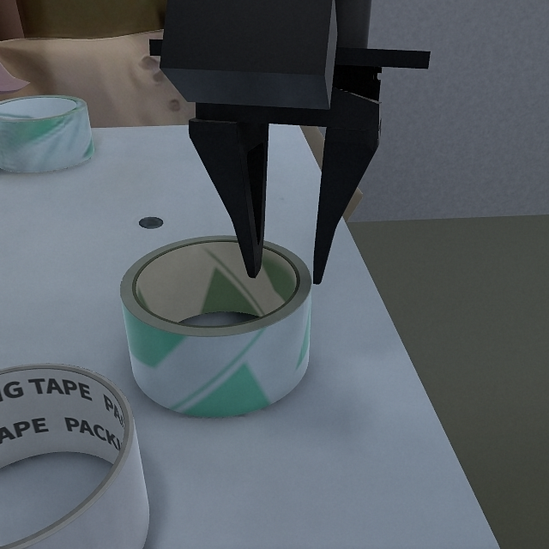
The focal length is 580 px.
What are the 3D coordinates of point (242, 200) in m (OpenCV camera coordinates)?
(-0.013, -0.031, 0.238)

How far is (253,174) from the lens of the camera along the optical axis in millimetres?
271

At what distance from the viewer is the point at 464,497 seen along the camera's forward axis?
226 millimetres

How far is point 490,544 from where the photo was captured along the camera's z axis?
20.9 cm

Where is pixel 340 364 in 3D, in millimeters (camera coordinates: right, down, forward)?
(34, 46, 295)

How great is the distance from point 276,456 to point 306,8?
0.175m

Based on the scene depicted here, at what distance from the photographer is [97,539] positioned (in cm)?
17.6

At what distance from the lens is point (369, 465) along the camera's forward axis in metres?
0.240

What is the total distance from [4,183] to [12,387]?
0.333 meters

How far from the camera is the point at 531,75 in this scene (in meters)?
1.570

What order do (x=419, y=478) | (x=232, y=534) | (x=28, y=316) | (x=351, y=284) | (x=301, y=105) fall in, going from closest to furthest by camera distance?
(x=301, y=105), (x=232, y=534), (x=419, y=478), (x=28, y=316), (x=351, y=284)

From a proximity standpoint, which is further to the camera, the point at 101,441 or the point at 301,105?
the point at 101,441

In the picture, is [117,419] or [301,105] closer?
[301,105]

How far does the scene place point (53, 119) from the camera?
0.505 m

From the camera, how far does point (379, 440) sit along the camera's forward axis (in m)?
0.251

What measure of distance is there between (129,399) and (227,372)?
0.187 ft

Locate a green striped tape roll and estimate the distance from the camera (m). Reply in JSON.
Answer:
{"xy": [228, 361], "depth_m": 0.246}

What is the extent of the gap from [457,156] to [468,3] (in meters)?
0.406
